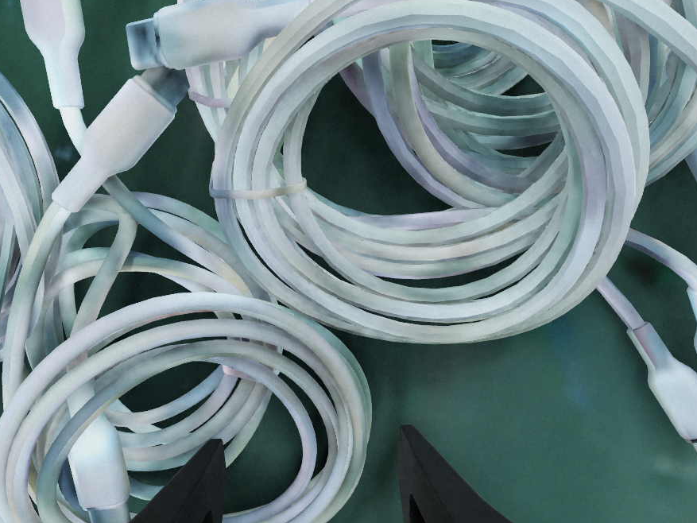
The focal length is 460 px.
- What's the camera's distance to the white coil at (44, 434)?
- About 9.3cm.
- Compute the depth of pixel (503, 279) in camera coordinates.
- Maybe 9.8cm.
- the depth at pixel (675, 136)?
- I'd estimate 9.5cm.
